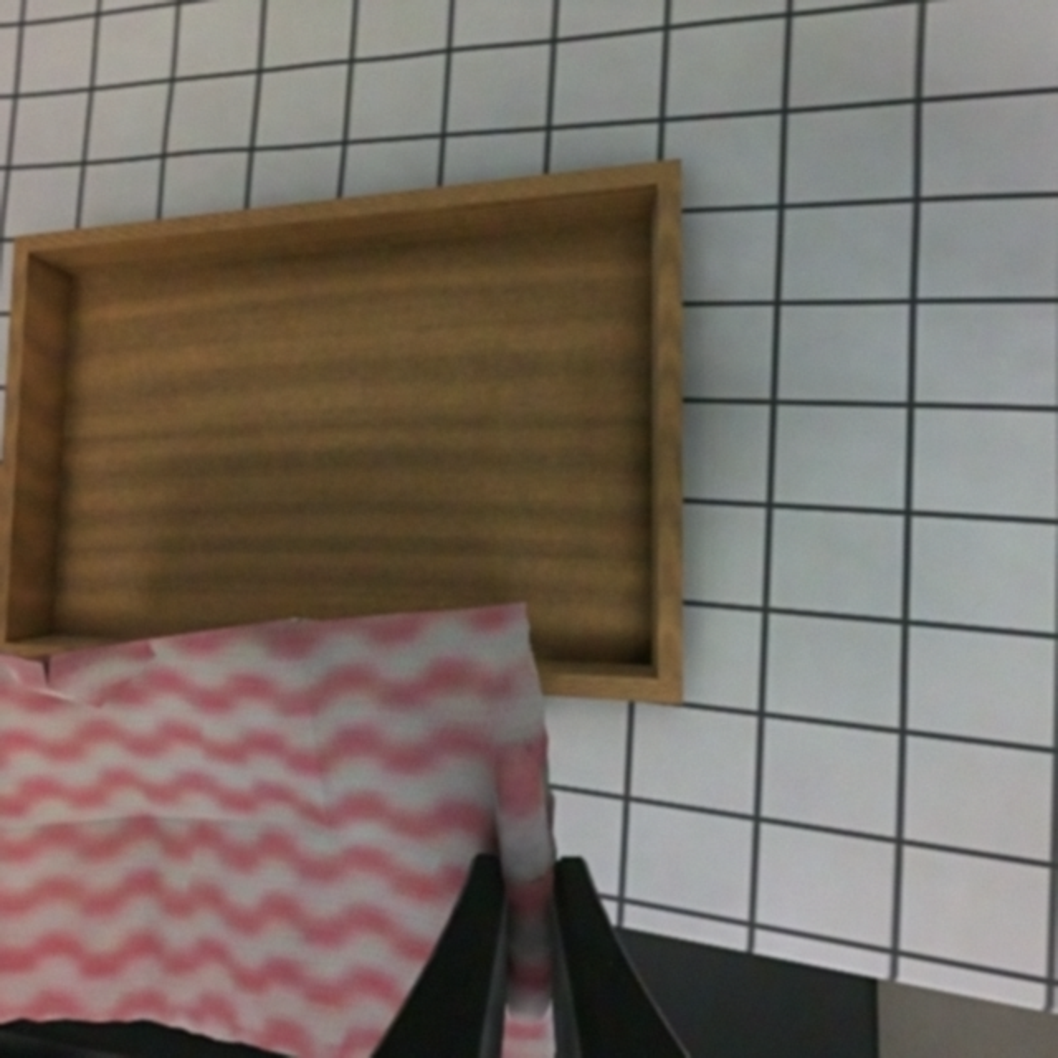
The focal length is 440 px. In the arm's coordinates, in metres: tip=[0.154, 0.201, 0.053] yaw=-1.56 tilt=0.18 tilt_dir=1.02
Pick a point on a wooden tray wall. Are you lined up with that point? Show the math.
Wooden tray wall: at (33, 513)
Going straight down, the gripper lands at: (563, 717)
Gap right in the picture ≈ -0.239 m
Gap up in the picture ≈ 0.085 m
Picture right, in the arm's axes = (cos(yaw), sin(yaw)) = (cos(-1.56), sin(-1.56)) = (0.011, -1.000)
Picture up, in the arm's axes = (-sin(yaw), cos(yaw)) = (1.000, 0.011)
Move = gap right × picture right + gap up × picture up = -0.239 × (0.011, -1.000) + 0.085 × (1.000, 0.011) = (0.082, 0.240) m
Target = tip + move = (0.154, 0.201) + (0.082, 0.240) = (0.236, 0.441) m
Distance to move = √(0.082² + 0.240²) = 0.254 m
Lined up (within 0.02 m)? 0.254 ≥ 0.02, so no
